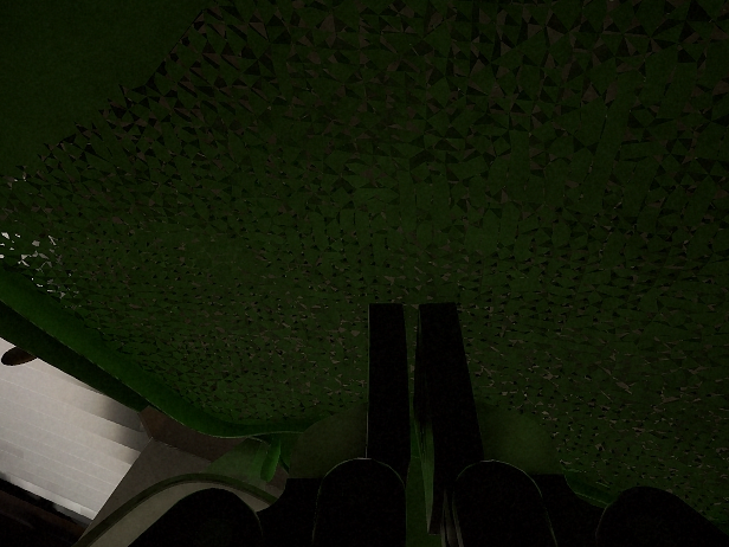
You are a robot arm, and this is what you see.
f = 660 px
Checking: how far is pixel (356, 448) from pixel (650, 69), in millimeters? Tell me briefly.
Taking depth into account, pixel (356, 448) and pixel (650, 69) are 68 millimeters apart.
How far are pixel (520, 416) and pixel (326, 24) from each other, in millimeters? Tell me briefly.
The distance separating pixel (520, 416) and pixel (326, 24) is roughly 158 millimeters.
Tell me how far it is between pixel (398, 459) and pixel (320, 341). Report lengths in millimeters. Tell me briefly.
Going straight from pixel (398, 459) to pixel (320, 341) covers 84 millimeters.
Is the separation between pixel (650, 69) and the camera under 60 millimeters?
no
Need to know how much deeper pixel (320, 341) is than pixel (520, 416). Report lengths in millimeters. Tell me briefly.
Behind pixel (520, 416), at a greater camera distance, sits pixel (320, 341), by 72 millimeters.
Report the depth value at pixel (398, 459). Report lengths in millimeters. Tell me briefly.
Pixel (398, 459) sits 95 millimeters from the camera.
